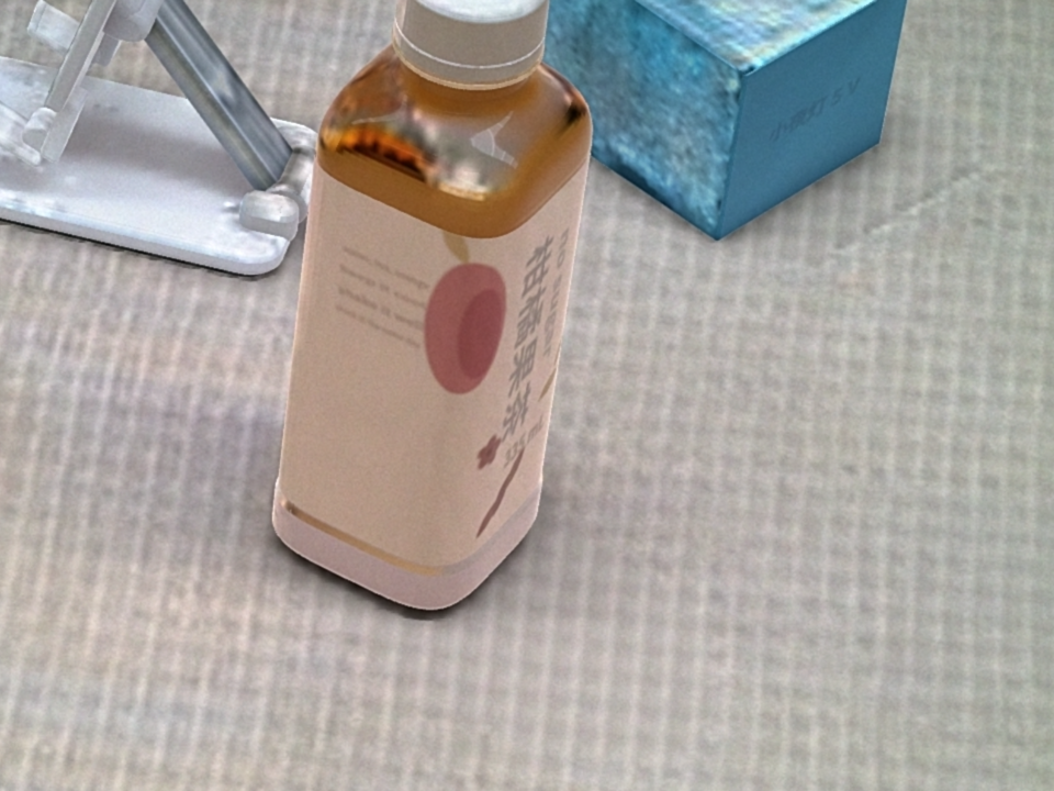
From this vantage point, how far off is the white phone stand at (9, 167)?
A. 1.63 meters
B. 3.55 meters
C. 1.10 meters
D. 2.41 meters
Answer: A
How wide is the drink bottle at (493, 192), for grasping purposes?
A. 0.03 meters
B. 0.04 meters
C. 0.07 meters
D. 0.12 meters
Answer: C
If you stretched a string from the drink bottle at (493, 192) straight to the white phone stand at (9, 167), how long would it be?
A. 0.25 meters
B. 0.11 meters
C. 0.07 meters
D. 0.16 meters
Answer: A
